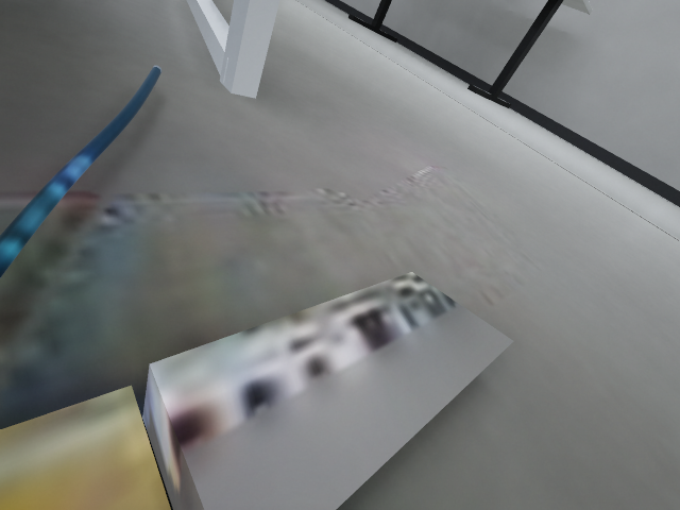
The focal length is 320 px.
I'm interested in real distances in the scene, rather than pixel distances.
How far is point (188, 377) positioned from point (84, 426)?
19 mm

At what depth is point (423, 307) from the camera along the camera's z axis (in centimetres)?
12.1

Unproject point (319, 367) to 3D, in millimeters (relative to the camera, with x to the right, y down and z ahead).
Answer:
(-5, 29, 84)

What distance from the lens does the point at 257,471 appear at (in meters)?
0.061

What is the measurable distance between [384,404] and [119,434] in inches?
2.27

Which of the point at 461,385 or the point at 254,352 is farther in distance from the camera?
the point at 461,385

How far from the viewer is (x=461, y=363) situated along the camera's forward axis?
0.107m

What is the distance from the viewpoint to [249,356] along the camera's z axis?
0.078 meters

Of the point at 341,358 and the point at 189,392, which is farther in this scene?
the point at 341,358

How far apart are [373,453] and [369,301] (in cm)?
4.8

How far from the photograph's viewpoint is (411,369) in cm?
9.6

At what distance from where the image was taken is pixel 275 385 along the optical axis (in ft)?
0.247

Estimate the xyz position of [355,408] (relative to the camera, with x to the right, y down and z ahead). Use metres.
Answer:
(0.004, 0.037, 0.079)

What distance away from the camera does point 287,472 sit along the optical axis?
63 mm

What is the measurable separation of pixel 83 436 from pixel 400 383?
0.232 ft

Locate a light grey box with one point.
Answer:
(309, 418)

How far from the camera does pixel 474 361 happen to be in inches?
4.34

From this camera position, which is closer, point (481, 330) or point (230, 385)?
point (230, 385)
